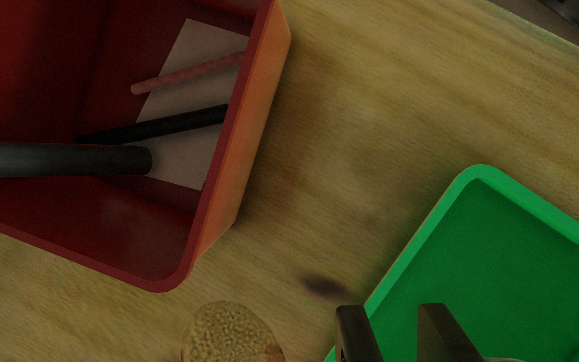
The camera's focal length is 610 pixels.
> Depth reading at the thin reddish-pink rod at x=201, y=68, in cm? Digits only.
31.6
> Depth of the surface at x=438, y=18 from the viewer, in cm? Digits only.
30.1
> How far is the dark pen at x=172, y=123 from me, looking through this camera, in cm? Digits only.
31.6
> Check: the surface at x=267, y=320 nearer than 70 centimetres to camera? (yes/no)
Yes
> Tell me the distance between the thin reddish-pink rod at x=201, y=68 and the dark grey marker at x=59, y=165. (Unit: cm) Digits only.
8.6
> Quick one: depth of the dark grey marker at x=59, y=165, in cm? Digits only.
28.5
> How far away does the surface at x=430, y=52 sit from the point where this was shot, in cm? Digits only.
30.3
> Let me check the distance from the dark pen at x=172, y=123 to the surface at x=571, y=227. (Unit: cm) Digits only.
19.4
